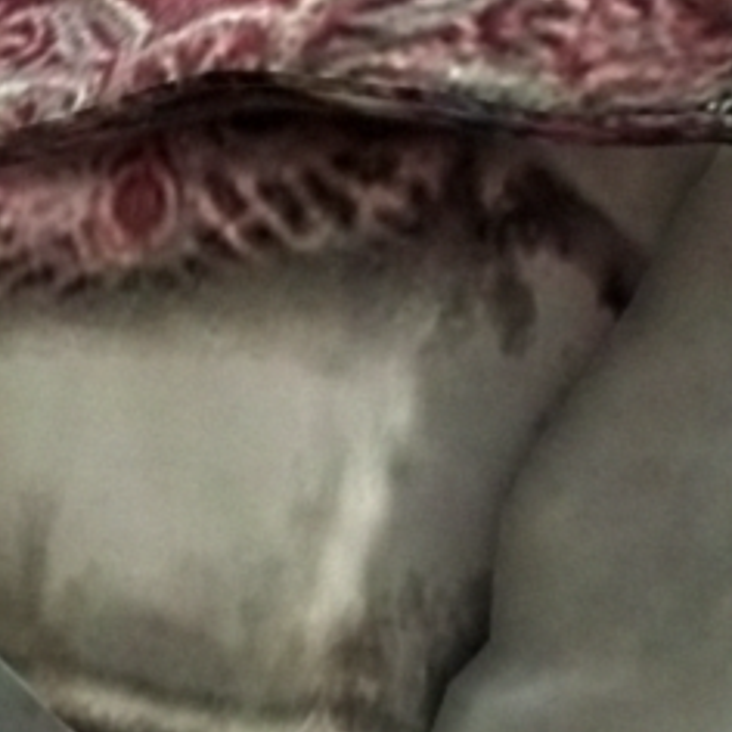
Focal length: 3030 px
What's the distance to the point at <379, 128> from the camera position, in centimetres? The point at <379, 128> sits about 51.5 cm away.
please estimate depth for the point at <624, 125>
(Unit: centimetres) Maybe 48.9 cm.
Judge whether the point at <677, 392> lies more than 20 cm away from the camera. Yep.
Distance of the point at <714, 603> from the lens, in centimetres? Depth: 50.6 cm.
Tell me how far into the scene the point at <510, 705> sits, measured from the camera. (Unit: centimetres) The depth is 51.2 cm.
What distance is the point at <590, 181> from the camera at, in centimetres? Roughly 52.2 cm.
